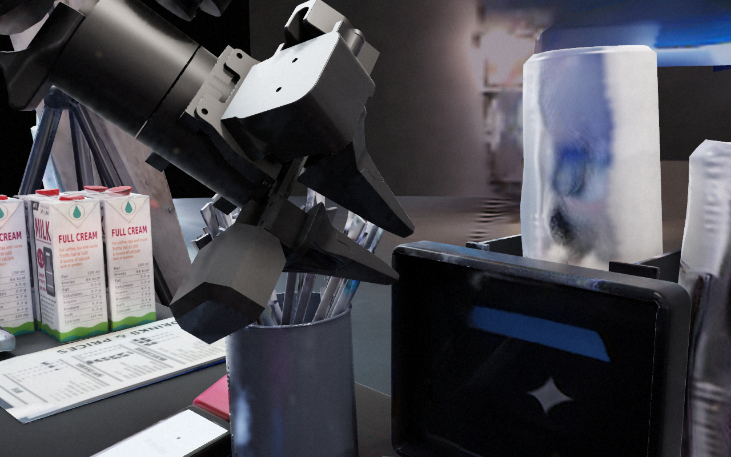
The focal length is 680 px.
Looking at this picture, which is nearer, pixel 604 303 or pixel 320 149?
pixel 320 149

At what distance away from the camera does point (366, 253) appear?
366 mm

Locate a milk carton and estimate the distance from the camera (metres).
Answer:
(66, 249), 0.930 metres

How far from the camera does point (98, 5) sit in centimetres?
30.2

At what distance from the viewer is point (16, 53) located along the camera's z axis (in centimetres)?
30.7

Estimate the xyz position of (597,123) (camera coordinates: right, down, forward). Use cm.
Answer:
(13.7, -6.2, 40.4)

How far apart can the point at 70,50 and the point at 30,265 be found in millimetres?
782

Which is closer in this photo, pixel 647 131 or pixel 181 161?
pixel 181 161

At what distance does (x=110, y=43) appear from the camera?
11.94 inches

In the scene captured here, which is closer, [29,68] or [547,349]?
[29,68]

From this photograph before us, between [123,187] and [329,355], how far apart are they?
0.63 m

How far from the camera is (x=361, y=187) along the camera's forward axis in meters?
0.39

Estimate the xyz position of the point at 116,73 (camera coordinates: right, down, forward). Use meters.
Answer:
(-0.112, -0.069, 0.307)

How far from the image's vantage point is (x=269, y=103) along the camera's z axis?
0.972 ft

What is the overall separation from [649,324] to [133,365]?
0.66 metres

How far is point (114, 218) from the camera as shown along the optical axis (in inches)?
38.27

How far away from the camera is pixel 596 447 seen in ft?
1.29
